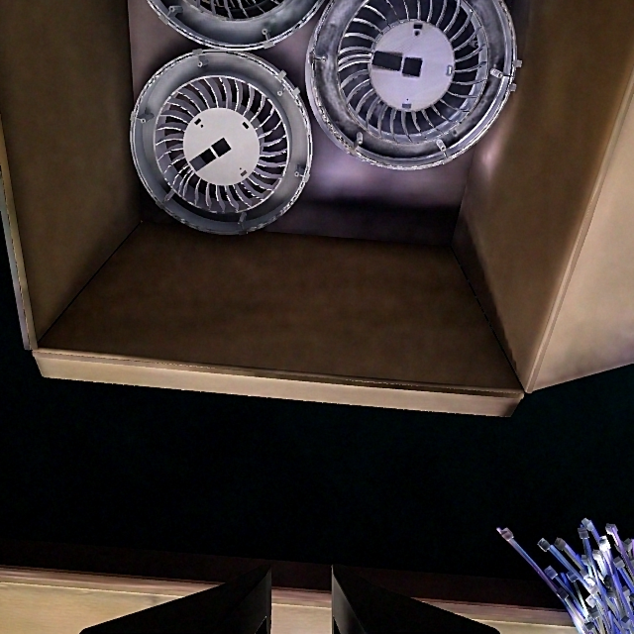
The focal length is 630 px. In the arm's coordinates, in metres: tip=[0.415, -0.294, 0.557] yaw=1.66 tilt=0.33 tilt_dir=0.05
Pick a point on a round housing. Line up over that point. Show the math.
Round housing: pixel (277, 28)
Where the gripper would land: (320, 164)
Offset right in the image ≈ -0.033 m
Offset up in the image ≈ 0.119 m
Image right, in the arm's axes = (cos(yaw), sin(yaw)) = (cos(1.66), sin(1.66)) = (-0.089, 0.996)
Image up, in the arm's axes = (-sin(yaw), cos(yaw)) = (-0.996, -0.089)
Move = offset right × image right + offset up × image up = -0.033 × (-0.089, 0.996) + 0.119 × (-0.996, -0.089) = (-0.116, -0.043) m
New position = tip + move = (0.415, -0.294) + (-0.116, -0.043) = (0.299, -0.337) m
Length of the move = √((-0.116)² + (-0.043)²) = 0.124 m
Lined up before the move (within 0.02 m)? 0.124 ≥ 0.02, so no
